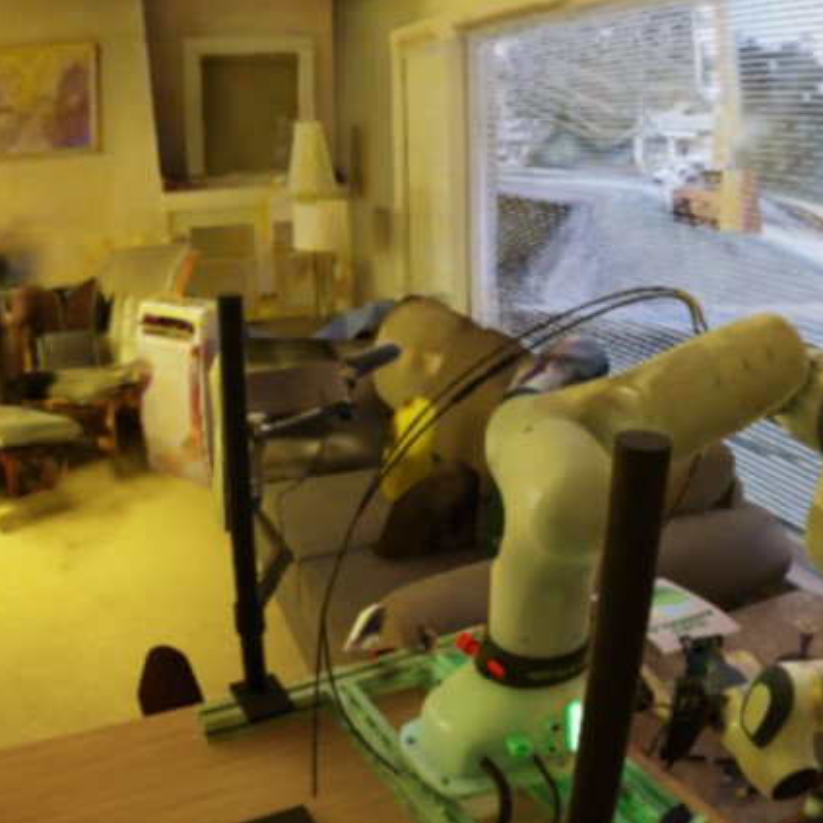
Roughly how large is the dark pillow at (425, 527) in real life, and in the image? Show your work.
Physical size ≈ 22.4 cm
Edge pixels: (422, 558), (431, 472)
Size in the image = √((431 - 422)² + (558 - 472)²) = 86 px
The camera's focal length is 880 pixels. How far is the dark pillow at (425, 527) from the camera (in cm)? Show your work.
Distance from the camera = focal length · physical size / size in the image = 880 · 22.4 / 86 = 229.2 cm
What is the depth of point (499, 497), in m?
2.08
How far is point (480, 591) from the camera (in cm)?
155.0
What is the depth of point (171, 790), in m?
0.92
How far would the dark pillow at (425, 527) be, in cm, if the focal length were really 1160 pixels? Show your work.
Distance from the camera = focal length · physical size / size in the image = 1160 · 22.4 / 86 = 302.1 cm
